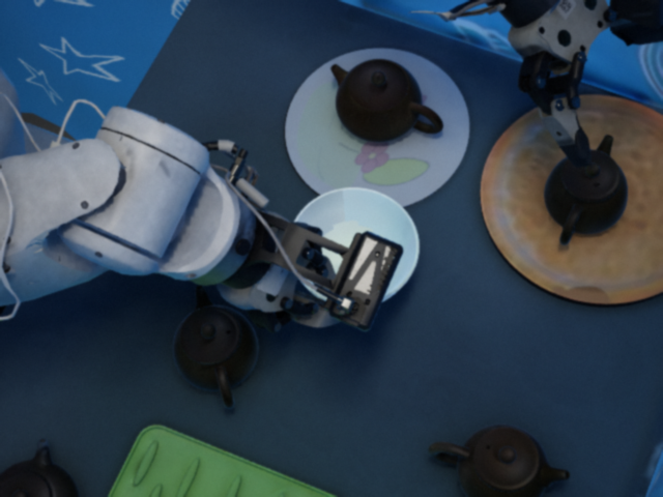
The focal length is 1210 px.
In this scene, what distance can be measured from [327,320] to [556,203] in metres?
0.265

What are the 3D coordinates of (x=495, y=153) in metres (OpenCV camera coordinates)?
(0.159, -0.092, 1.168)

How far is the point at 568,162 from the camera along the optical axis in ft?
3.617

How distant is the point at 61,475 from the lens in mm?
1028

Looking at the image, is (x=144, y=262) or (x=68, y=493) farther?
(x=68, y=493)

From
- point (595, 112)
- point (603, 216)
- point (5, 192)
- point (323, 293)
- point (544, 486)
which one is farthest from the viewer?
point (595, 112)

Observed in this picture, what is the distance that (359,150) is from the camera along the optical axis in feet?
3.881

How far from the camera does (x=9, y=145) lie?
1.082 m

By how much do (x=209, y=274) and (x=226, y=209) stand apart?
51 millimetres

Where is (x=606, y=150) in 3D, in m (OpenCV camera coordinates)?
(0.255, -0.091, 1.118)

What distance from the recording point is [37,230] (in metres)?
0.792

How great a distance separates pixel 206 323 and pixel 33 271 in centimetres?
24.5

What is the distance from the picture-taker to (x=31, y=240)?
2.608 feet

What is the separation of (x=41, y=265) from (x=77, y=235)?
43 millimetres

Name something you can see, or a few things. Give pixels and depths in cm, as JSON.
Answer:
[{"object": "dark teapot", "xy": [56, 472], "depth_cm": 102.7}]

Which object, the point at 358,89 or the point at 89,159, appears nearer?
the point at 89,159

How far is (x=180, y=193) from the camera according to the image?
0.816 metres

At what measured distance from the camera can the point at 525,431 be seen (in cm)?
102.4
